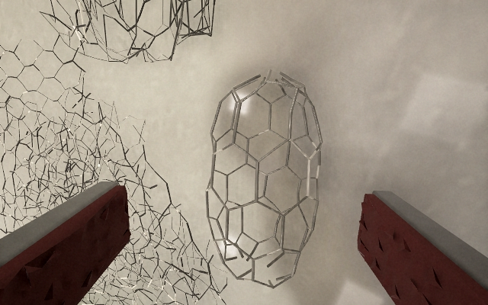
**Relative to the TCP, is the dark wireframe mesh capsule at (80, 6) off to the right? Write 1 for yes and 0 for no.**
0

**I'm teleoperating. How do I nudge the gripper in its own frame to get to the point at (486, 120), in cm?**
7.7 cm right, 2.5 cm up, 2.0 cm forward.

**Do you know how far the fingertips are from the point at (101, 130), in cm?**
12.9 cm.

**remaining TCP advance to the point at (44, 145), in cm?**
11.5 cm.

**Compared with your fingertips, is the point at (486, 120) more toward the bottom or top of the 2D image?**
Top.

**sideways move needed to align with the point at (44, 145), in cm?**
14.7 cm left.

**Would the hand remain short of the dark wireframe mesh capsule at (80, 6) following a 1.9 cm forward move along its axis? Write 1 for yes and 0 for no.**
1

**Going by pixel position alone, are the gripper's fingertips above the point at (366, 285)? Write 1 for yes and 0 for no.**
1.

